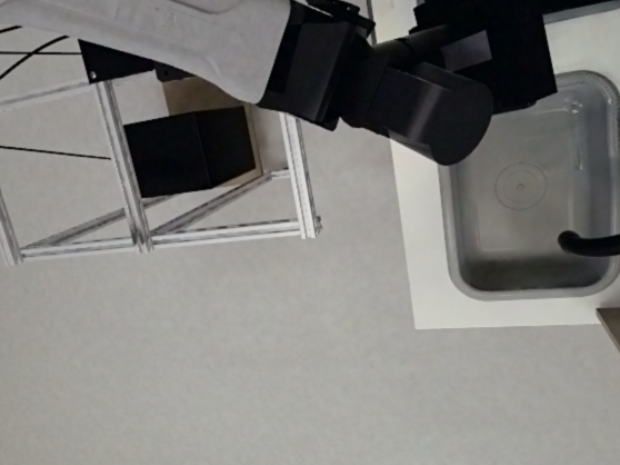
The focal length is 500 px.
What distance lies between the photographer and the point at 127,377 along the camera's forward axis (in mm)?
1698

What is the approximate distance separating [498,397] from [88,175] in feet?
4.433

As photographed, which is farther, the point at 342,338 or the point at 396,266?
the point at 342,338

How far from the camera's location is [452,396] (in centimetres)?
140.1

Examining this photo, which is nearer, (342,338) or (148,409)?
(342,338)

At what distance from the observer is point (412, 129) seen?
31.3cm

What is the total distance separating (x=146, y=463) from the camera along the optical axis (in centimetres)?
179.1

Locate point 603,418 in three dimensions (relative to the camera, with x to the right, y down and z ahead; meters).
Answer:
(0.757, 0.480, 1.309)

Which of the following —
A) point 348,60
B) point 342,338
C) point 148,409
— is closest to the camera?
point 348,60

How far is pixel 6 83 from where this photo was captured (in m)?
1.491

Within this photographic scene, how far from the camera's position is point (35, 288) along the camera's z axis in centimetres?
169.3

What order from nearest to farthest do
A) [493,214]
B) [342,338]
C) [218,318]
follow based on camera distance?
[493,214] → [342,338] → [218,318]

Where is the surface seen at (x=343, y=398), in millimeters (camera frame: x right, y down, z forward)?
(101, 498, 1495)

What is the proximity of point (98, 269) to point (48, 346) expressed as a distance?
16.20 inches

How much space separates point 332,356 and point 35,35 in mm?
1273

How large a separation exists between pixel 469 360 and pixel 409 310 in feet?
0.685

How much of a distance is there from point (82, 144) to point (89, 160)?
0.052 metres

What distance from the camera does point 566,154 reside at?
596 millimetres

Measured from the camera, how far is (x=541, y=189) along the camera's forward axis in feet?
2.015

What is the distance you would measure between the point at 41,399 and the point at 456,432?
1.487 meters

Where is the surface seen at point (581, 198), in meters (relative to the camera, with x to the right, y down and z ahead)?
(0.321, -0.040, 0.601)

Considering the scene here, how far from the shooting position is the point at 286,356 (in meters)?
1.506

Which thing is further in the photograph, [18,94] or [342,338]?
[342,338]
